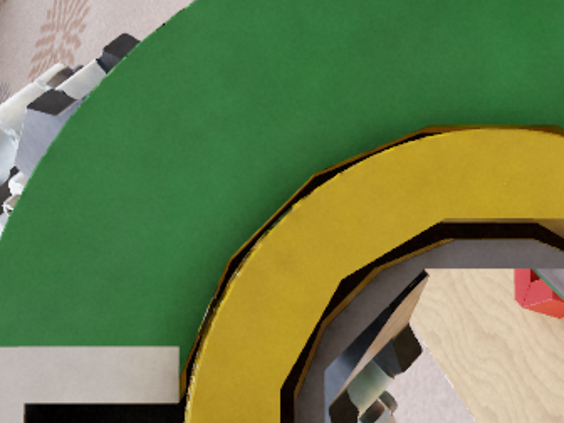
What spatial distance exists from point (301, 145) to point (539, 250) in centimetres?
3.1

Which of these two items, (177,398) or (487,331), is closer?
(177,398)

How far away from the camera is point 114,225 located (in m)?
0.140

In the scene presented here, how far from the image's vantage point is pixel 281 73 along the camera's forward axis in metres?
0.140

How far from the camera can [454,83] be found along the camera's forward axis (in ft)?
0.460

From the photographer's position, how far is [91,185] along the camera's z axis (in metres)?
0.140

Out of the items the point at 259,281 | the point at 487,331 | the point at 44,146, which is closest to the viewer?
the point at 259,281

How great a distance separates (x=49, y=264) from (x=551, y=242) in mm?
62

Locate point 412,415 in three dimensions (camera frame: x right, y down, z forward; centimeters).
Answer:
(18.7, 29.2, 172.4)

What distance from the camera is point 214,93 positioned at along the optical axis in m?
0.140

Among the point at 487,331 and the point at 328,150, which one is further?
the point at 487,331

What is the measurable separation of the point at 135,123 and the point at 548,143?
0.049 m

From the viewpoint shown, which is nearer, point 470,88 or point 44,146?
point 470,88

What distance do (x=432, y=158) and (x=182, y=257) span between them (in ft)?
0.103

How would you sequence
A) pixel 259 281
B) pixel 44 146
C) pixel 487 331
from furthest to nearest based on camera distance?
pixel 487 331 → pixel 44 146 → pixel 259 281

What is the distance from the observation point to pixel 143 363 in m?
0.139

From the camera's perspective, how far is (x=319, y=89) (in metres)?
0.140

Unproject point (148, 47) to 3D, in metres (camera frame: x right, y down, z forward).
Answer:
(-0.016, -0.020, 0.141)

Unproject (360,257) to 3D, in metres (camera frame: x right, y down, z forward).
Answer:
(0.009, 0.005, 0.135)

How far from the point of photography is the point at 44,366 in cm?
14.0

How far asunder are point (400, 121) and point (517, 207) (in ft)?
0.055

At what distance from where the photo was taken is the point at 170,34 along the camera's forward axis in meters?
0.141

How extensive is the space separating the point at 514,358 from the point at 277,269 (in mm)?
464
